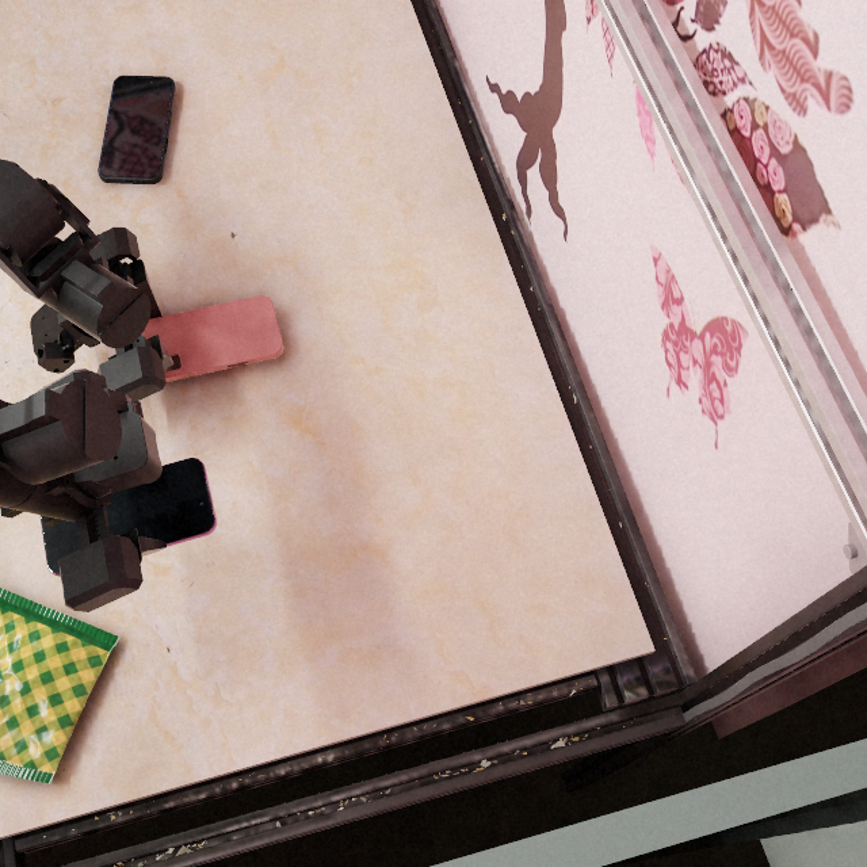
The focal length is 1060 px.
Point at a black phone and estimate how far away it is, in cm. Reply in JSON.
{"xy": [123, 146], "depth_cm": 123.5}
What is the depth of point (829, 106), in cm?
61.2
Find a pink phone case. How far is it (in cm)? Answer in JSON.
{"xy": [198, 337], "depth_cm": 112.1}
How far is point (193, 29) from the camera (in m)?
1.322
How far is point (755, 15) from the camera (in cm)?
66.7
